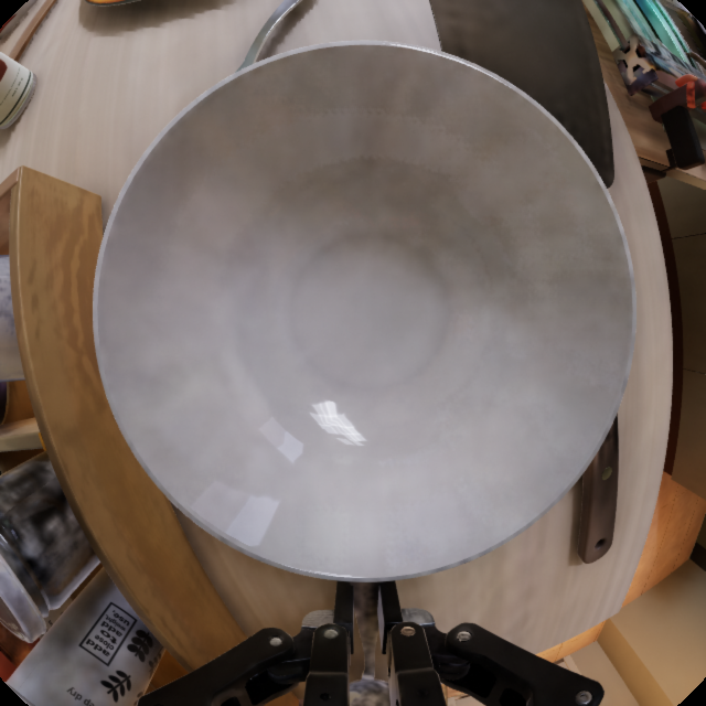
Measured from the camera, the white bowl seen at (435,349) is five inches away.
From the viewpoint of this photo, the surface at (543,72) is three inches away.
The distance from the camera to the surface at (339,511) is four inches.
Relative to the camera, the surface at (309,506) sits at a depth of four inches.
The distance from the surface at (543,72) to the white bowl seen at (435,349) is five inches.
